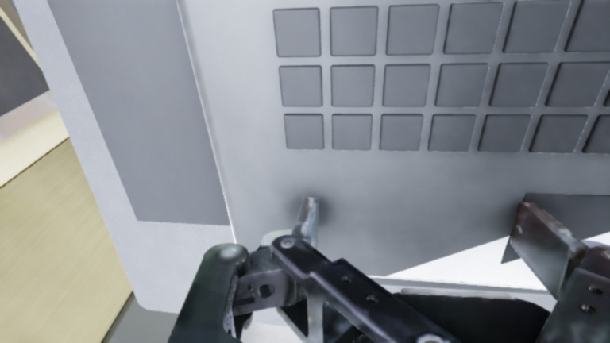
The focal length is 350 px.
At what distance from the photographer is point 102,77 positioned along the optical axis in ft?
0.572

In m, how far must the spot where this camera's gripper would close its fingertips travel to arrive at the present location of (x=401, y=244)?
0.019

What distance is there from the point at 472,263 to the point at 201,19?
0.162 m

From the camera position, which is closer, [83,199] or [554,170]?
[554,170]

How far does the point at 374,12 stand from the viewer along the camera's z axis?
0.112 metres

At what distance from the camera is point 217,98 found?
0.137 m

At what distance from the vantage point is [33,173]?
2.888 ft

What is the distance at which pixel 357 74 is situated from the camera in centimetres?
12.4

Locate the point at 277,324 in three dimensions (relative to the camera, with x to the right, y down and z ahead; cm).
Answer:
(-3.5, 19.4, 44.4)

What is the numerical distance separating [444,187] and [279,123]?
0.075 metres

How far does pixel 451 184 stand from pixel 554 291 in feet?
0.169

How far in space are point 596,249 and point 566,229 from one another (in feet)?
0.054

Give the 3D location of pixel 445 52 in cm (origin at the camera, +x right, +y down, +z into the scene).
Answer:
(4.7, -4.0, 11.6)

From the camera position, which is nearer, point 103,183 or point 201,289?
point 201,289

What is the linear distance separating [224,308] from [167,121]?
0.125 metres

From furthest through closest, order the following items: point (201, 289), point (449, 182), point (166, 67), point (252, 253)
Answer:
point (166, 67) > point (449, 182) > point (252, 253) > point (201, 289)

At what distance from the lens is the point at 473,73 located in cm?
11.9

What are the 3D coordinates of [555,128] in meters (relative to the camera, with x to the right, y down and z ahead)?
(0.091, -0.016, 0.127)

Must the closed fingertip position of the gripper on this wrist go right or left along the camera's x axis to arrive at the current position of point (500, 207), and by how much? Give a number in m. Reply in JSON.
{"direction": "right", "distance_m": 0.035}

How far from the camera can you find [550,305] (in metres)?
0.366

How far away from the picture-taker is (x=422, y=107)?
0.426 ft

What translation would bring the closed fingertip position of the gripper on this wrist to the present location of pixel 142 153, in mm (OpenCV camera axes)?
(-142, -27, 29)

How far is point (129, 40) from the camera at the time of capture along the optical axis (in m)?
0.162

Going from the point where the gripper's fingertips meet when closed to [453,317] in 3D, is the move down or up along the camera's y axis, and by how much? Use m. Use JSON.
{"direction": "down", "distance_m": 0.020}

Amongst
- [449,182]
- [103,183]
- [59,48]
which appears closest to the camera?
[449,182]

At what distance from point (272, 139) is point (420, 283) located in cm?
11.2

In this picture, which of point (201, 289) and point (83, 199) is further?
point (83, 199)
